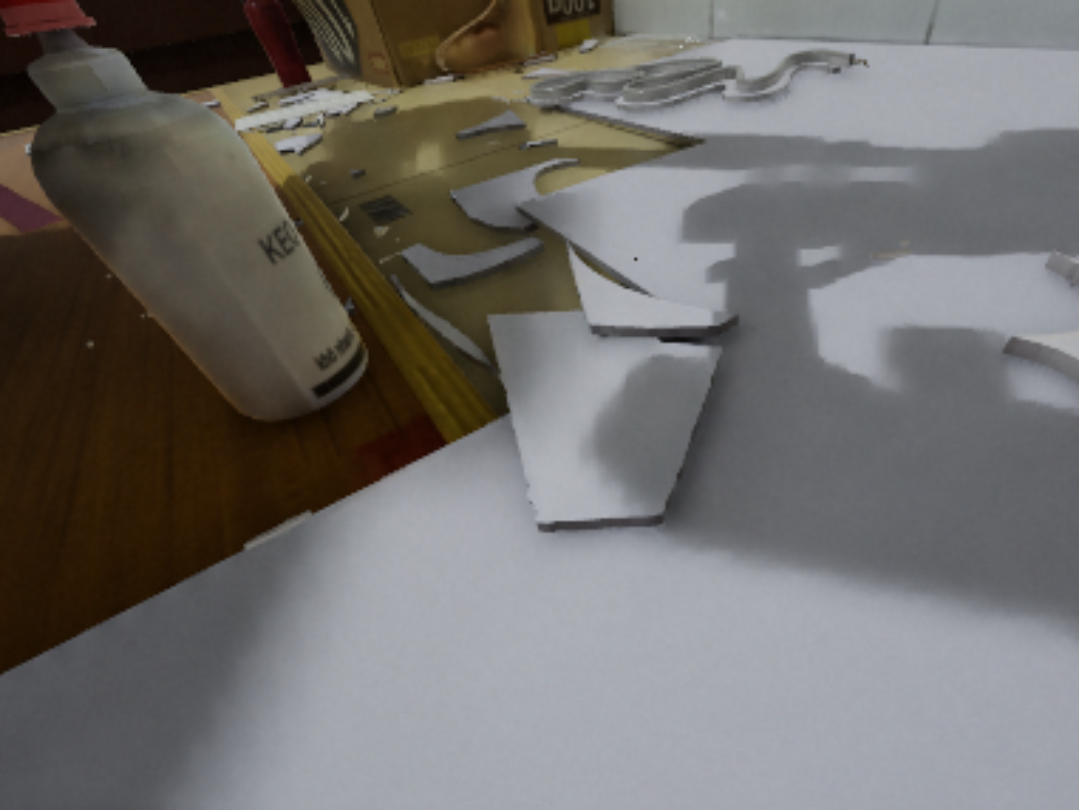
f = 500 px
Input: More than 0.13 m wide: is that true of the white glue bottle located at column 145, row 179?
(A) Yes (B) No
Output: B
Input: Looking at this photo, is the pink plastic ruler located at column 18, row 213 or the white foam offcut located at column 621, row 423 farther from where the picture was taken?
(A) the white foam offcut (B) the pink plastic ruler
Output: B
Input: How far from the pink plastic ruler located at column 18, row 213 is the white wavy strip located at column 635, row 83?
(A) 0.58 m (B) 0.82 m
Output: A
